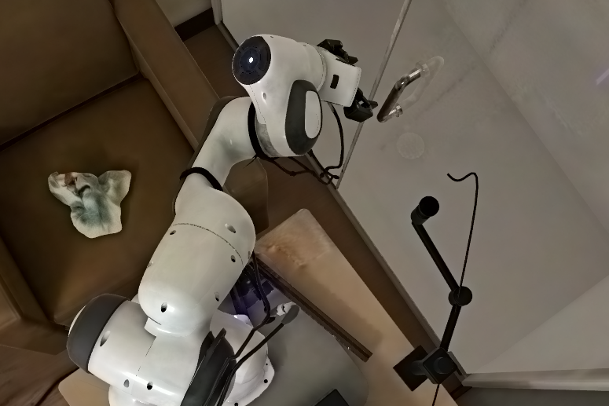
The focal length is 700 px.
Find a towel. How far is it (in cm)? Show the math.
Pixel: (88, 193)
Edge pixels: (89, 173), (91, 237)
Span in pixels = sqrt((91 - 89)^2 + (237 - 173)^2) = 64 px
True span: about 17.3 cm
Depth = focal length * true span / span in pixels = 700 * 17.3 / 64 = 189.2 cm
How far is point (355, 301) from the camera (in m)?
1.660
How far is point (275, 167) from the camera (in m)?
2.485
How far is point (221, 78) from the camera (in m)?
2.526
